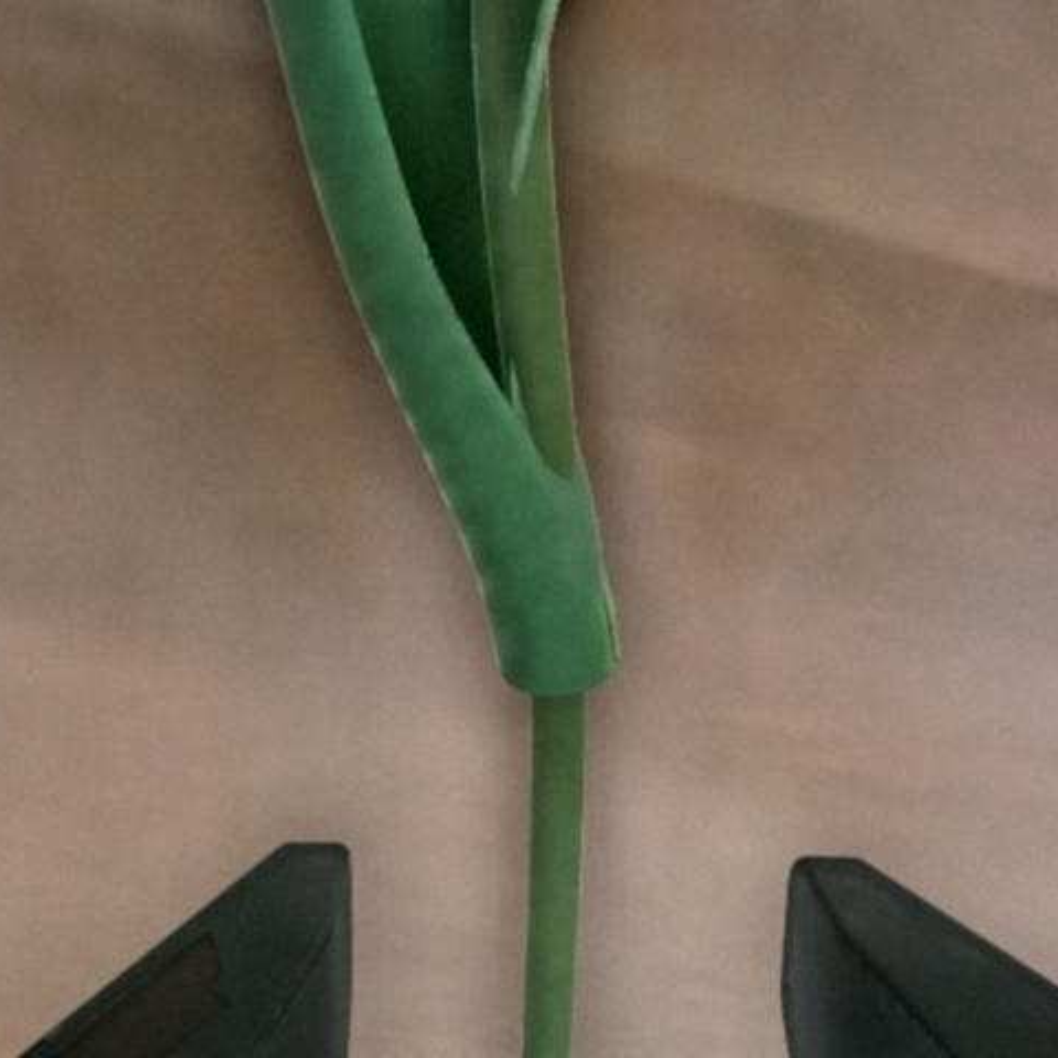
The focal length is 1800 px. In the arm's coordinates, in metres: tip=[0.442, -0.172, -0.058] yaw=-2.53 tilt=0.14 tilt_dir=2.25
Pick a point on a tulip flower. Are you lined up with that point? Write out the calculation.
Tulip flower: at (472, 223)
Going straight down, the gripper lands at: (561, 841)
Offset right in the image ~ -0.007 m
Offset up in the image ~ 0.040 m
Image right, in the arm's axes = (cos(yaw), sin(yaw)) = (cos(-2.53), sin(-2.53)) = (-0.819, -0.574)
Image up, in the arm's axes = (-sin(yaw), cos(yaw)) = (0.574, -0.819)
Move = offset right * image right + offset up * image up = -0.007 * (-0.819, -0.574) + 0.040 * (0.574, -0.819) = (0.029, -0.029) m
Target = tip + move = (0.442, -0.172) + (0.029, -0.029) = (0.471, -0.201) m
Distance to move = sqrt(0.029**2 + (-0.029)**2) = 0.041 m
Lined up (within 0.02 m)? 0.041 >= 0.02, so no
